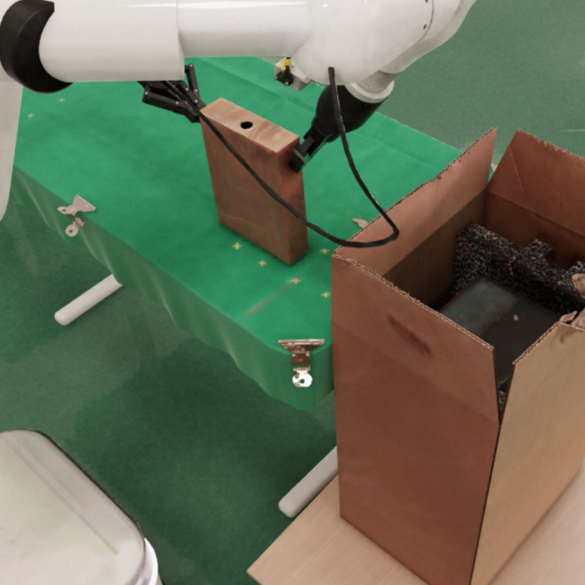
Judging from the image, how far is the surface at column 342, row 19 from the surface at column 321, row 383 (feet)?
The Euclidean distance from the surface at column 342, row 19 to the surface at column 321, row 383 measures 2.5 ft.
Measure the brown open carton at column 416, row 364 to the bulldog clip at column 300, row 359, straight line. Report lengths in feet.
The distance from the brown open carton at column 416, row 364 to the bulldog clip at column 300, row 359 is 0.7 ft.
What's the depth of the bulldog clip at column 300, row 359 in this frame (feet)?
Judging by eye, the bulldog clip at column 300, row 359 is 4.3 ft from the camera.
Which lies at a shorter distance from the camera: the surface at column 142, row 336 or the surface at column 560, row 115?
Comparing how far the surface at column 142, row 336 and the surface at column 560, row 115 are from the camera, the nearer is the surface at column 142, row 336.
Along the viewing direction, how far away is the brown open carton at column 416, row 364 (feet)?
The camera is separated from the brown open carton at column 416, row 364 by 3.9 ft.
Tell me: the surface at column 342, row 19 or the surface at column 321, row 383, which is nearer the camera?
Out of the surface at column 342, row 19 and the surface at column 321, row 383, closest to the camera is the surface at column 342, row 19.
